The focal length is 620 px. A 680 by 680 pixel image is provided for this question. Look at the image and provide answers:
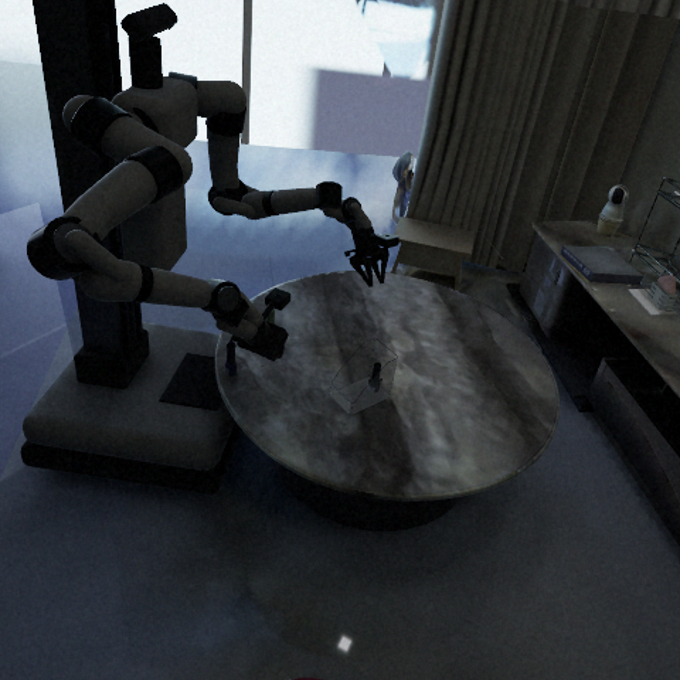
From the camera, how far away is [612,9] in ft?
6.80

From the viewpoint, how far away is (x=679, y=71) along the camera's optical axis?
214.0cm

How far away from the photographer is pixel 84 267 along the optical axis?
96.4 centimetres

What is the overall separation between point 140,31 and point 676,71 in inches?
77.76

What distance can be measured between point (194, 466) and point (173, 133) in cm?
76.7

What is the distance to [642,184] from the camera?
2370 mm

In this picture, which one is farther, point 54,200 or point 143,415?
point 54,200

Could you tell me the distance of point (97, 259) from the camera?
0.96 metres

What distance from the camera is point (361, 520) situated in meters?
1.57

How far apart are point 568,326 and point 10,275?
2029 millimetres

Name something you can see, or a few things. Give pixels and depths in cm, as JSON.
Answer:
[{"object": "flat box", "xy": [592, 259], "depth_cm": 203.5}, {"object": "clear plastic container", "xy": [350, 390], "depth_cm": 151.5}]

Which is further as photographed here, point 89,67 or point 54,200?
point 54,200

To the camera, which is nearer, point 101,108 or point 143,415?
point 101,108

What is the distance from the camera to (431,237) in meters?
2.42

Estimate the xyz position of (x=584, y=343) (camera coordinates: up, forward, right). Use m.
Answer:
(-0.013, 2.192, 0.890)

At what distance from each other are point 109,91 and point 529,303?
1.70m

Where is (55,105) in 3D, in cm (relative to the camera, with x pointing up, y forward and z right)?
(46.4, 123.5, -55.8)

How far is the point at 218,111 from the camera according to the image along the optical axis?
4.555 feet
